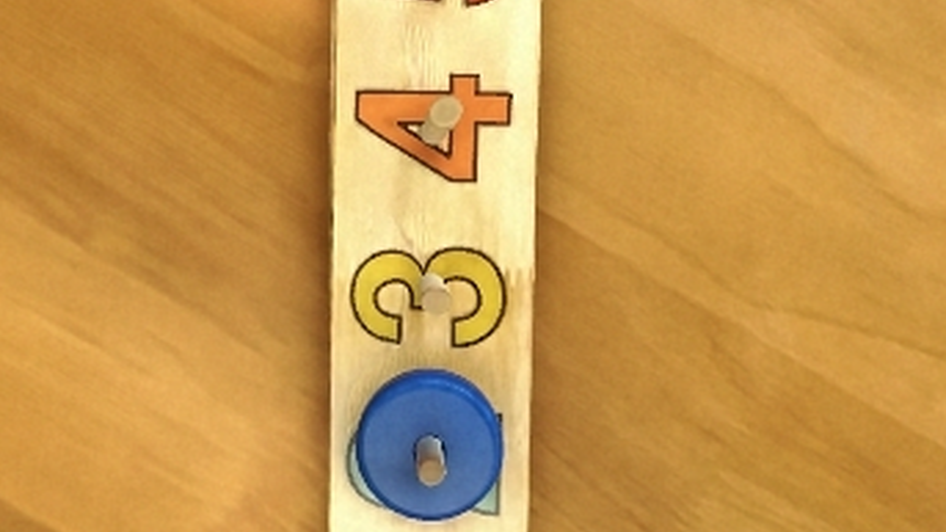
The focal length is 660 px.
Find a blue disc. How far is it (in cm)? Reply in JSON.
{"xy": [448, 417], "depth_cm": 16.7}
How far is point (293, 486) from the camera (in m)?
0.191
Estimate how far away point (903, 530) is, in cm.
18.9
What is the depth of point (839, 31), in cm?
18.4
